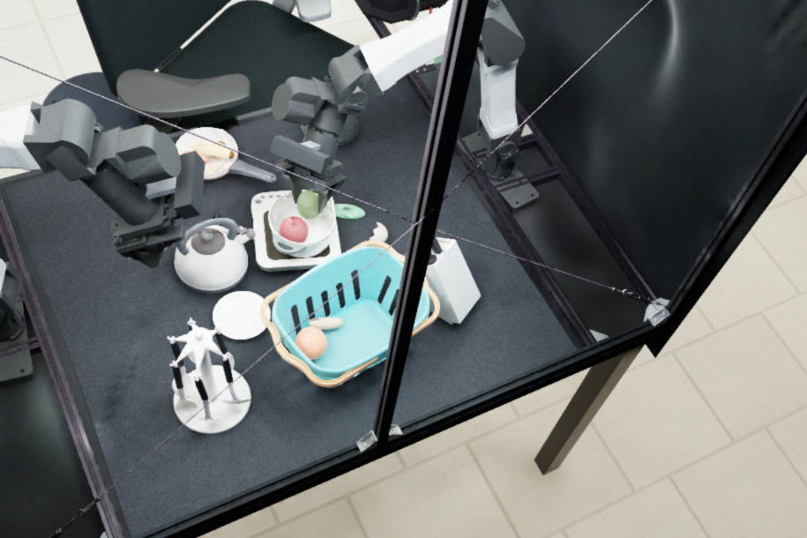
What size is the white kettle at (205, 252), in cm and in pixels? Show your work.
True size ≈ 13.0 cm
Edge pixels: (177, 246), (247, 263)
Size in pixels = sqrt((247 - 177)^2 + (263 - 246)^2) = 72 px
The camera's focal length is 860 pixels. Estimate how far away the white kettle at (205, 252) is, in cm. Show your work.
Distance from the camera = focal length * true size / size in pixels = 860 * 13.0 / 72 = 155.3 cm
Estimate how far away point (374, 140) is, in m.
1.76
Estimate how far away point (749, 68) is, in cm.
124.4
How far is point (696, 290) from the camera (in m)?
1.55
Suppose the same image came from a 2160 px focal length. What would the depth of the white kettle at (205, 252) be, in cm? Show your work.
Distance from the camera = focal length * true size / size in pixels = 2160 * 13.0 / 72 = 390.0 cm
